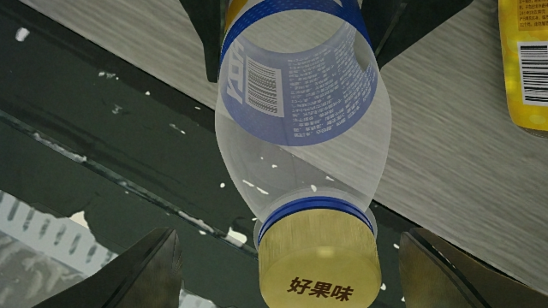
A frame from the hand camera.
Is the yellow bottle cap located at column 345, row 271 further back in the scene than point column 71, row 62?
nope
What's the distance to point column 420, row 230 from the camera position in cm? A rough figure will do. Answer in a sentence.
Point column 420, row 230 sits about 14 centimetres away.
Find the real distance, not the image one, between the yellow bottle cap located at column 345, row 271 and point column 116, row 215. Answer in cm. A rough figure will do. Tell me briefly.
roughly 27 centimetres
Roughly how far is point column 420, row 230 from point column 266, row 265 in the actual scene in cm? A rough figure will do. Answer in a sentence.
The distance is about 4 centimetres.
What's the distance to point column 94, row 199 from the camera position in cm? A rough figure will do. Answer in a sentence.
That's 38 centimetres.
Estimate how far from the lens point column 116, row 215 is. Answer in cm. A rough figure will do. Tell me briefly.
Somewhere near 39 centimetres.
